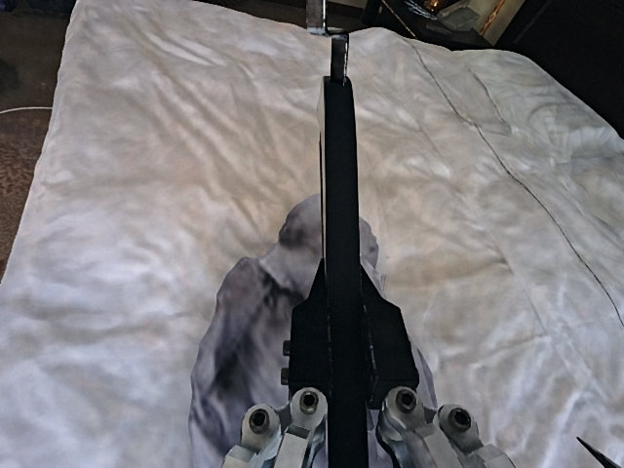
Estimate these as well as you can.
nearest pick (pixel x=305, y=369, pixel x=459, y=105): pixel x=305, y=369
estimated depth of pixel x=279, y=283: 543 millimeters
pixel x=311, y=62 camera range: 1194 millimeters
